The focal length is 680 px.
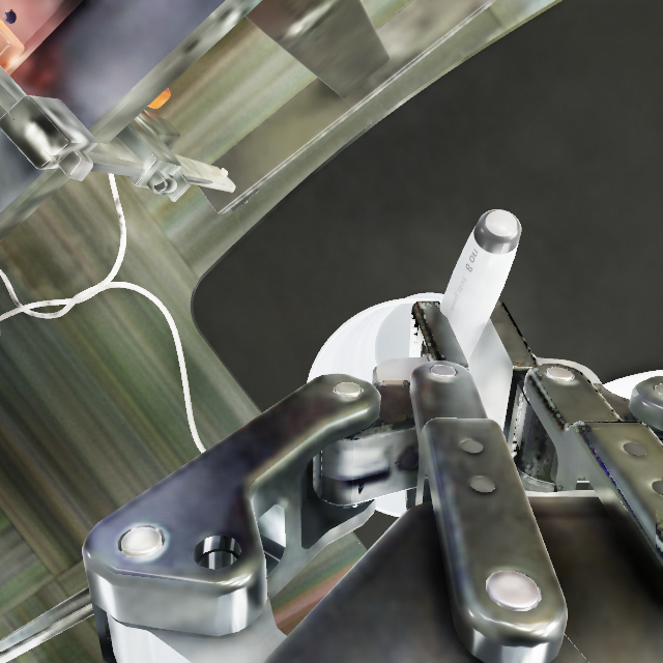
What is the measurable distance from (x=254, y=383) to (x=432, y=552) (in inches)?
12.72

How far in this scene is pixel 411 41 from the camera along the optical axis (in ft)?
2.964

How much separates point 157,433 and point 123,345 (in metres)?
0.168

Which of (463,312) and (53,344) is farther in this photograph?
(53,344)

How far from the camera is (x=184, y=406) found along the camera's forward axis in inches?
46.78

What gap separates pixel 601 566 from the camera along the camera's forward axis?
0.086 metres

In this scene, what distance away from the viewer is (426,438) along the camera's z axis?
0.340ft

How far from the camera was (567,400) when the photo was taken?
0.391 ft

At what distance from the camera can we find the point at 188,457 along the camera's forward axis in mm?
1206

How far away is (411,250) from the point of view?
373 mm

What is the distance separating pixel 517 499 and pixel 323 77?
29.91 inches

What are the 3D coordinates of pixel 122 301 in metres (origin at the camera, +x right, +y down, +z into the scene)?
(-0.362, -0.051, 1.172)

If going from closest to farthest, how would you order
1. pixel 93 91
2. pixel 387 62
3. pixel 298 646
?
1. pixel 298 646
2. pixel 93 91
3. pixel 387 62

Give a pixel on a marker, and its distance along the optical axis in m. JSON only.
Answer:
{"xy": [460, 305], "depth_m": 0.150}

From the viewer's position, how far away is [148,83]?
0.304 m

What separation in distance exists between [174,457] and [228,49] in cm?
69.5

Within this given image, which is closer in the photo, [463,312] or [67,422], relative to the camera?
[463,312]

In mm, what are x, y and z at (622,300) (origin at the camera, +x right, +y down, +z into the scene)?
(154, -16, 357)
